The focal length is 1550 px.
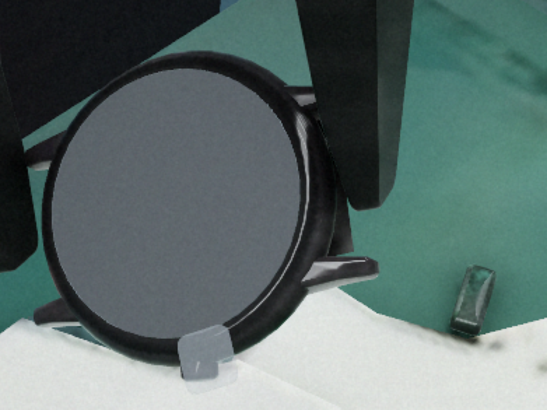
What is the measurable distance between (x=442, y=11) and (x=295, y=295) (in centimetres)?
26.4

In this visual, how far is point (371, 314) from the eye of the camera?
1.251ft

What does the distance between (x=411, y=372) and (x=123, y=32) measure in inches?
14.68

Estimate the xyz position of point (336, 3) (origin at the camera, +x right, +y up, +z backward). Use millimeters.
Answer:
(8, 25, -193)

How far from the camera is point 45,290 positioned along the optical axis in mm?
379

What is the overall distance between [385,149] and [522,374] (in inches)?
7.04

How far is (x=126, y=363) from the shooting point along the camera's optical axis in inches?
14.11

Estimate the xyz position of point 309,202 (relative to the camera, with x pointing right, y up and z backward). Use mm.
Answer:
(5, 0, -212)

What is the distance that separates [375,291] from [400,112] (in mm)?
178

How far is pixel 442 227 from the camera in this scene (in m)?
0.405

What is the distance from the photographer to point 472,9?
465 millimetres

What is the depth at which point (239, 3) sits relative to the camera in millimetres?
456

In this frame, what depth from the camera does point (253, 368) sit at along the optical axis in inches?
14.20

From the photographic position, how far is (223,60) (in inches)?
8.73
